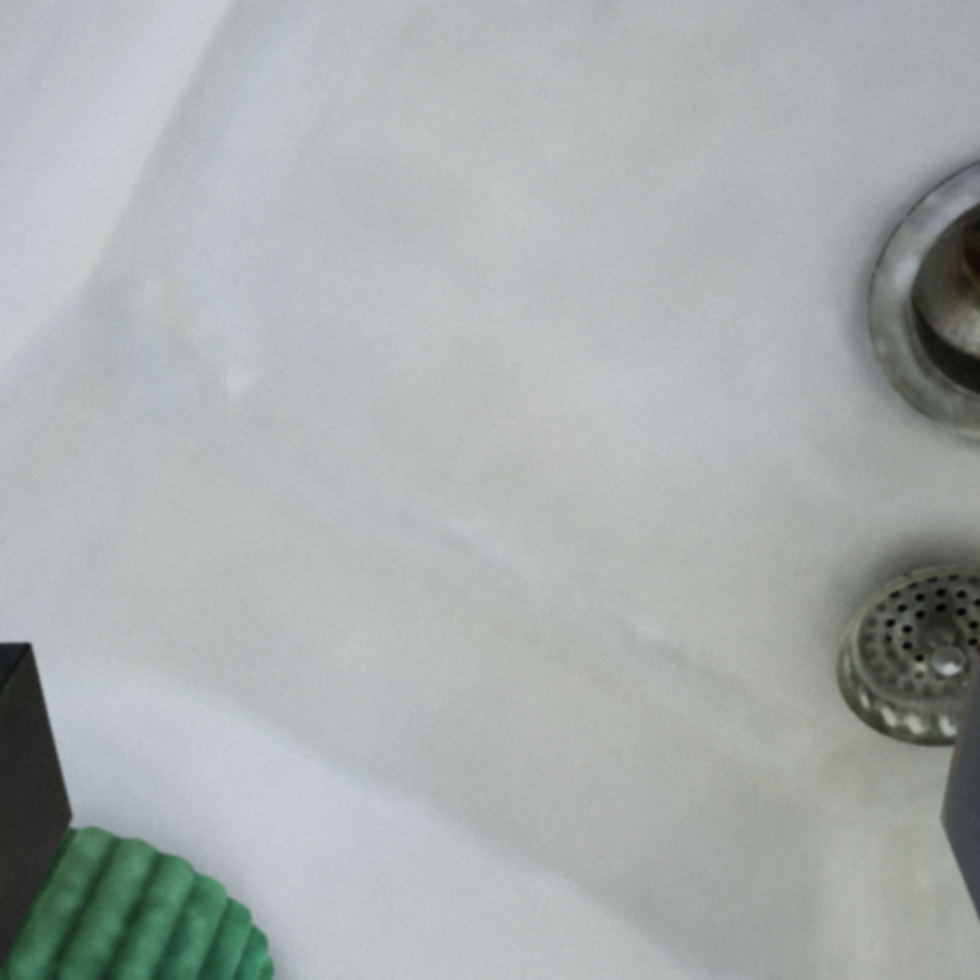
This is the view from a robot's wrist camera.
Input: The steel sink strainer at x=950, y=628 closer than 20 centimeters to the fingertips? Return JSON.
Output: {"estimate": false}
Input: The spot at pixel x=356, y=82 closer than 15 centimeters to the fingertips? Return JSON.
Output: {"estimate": false}
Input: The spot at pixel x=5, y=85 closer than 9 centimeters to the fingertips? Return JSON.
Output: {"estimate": false}
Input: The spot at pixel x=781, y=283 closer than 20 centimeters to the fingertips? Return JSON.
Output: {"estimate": false}
